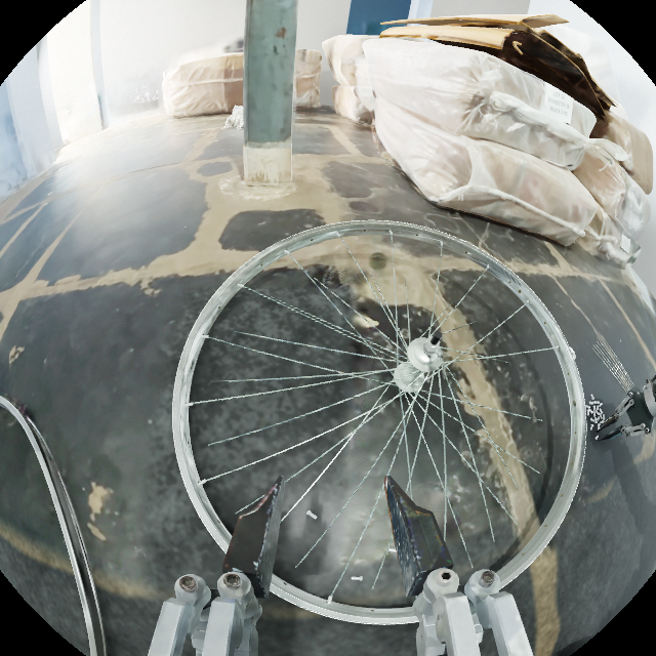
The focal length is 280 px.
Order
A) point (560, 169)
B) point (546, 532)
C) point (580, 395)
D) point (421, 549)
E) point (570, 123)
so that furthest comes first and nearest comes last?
point (560, 169) → point (570, 123) → point (580, 395) → point (546, 532) → point (421, 549)

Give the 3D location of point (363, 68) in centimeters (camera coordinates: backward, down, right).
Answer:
(-110.1, -147.3, 20.1)

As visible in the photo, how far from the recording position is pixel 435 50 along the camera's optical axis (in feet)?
1.658

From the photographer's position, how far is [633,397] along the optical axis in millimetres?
266

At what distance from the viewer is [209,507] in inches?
9.60

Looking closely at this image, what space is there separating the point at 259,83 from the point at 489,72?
59.6cm

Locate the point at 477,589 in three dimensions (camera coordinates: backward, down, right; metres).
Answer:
(-0.047, 0.074, 0.042)

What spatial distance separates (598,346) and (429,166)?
2.316 ft

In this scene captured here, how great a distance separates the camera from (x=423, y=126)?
2.307 feet

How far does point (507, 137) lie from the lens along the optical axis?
580 millimetres

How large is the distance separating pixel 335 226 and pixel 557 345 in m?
0.441

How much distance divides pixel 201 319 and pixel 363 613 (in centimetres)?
41.2

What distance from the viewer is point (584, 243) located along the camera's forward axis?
35.53 inches

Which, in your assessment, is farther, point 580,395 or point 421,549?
point 580,395

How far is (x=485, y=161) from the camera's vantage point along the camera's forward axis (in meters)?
0.615

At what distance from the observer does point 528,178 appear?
62.9 cm

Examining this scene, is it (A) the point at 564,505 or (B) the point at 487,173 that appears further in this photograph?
(B) the point at 487,173
